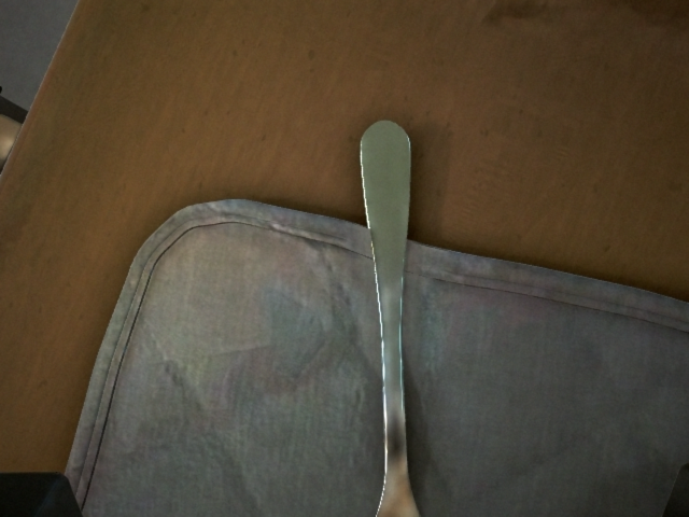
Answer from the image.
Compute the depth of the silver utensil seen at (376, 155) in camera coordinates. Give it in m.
Approximately 0.219m.

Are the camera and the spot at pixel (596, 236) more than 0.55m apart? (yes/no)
No

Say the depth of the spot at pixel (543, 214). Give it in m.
0.223m or so.

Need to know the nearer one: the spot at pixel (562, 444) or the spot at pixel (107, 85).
The spot at pixel (562, 444) is nearer.

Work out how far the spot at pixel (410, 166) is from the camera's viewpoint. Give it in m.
0.228m, roughly.

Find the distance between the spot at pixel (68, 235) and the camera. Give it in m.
Looks like 0.235m.

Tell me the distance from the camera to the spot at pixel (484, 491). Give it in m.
Depth: 0.206m.

